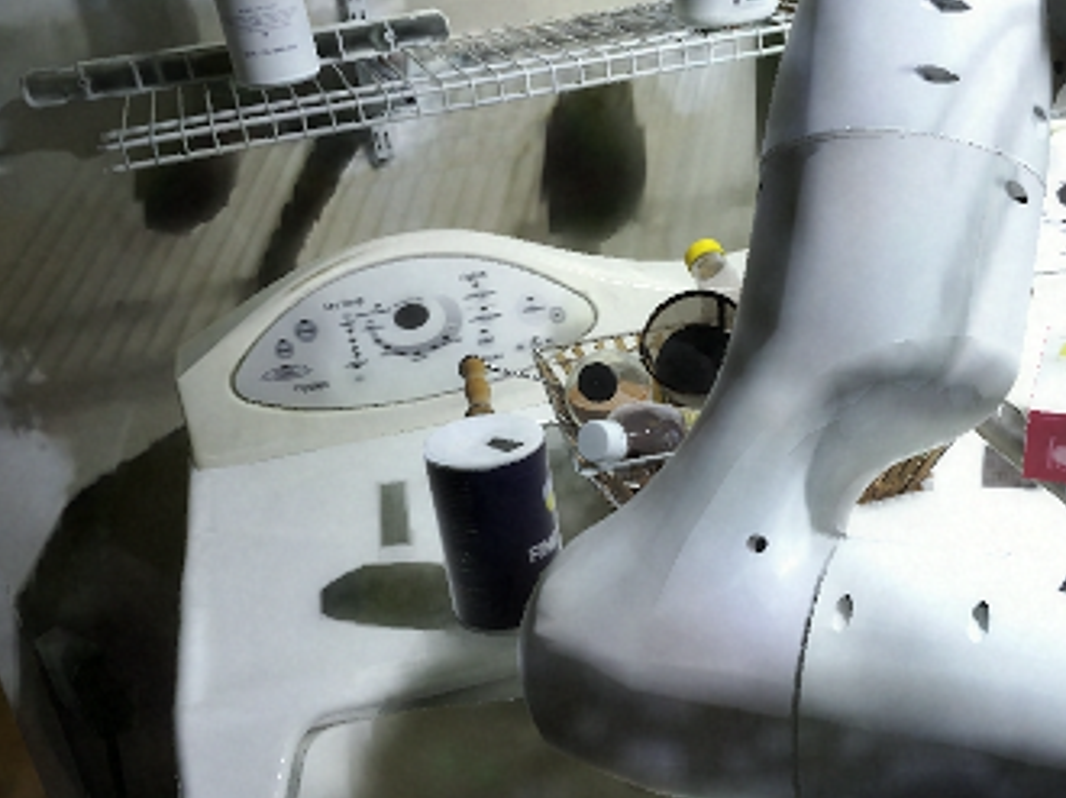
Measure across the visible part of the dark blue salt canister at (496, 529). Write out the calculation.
Physical span ≈ 15.7 cm
Endpoints: (479, 416), (513, 635)
Span in pixels = sqrt((513 - 479)^2 + (635 - 416)^2) = 222 px
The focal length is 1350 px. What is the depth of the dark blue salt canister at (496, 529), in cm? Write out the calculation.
Depth = focal length * physical span / span in pixels = 1350 * 15.7 / 222 = 95.5 cm
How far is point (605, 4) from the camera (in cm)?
152.4
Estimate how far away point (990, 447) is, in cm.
113.8
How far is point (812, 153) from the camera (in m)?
0.489
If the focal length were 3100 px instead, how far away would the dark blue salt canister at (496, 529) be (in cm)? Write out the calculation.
Depth = focal length * physical span / span in pixels = 3100 * 15.7 / 222 = 219.2 cm
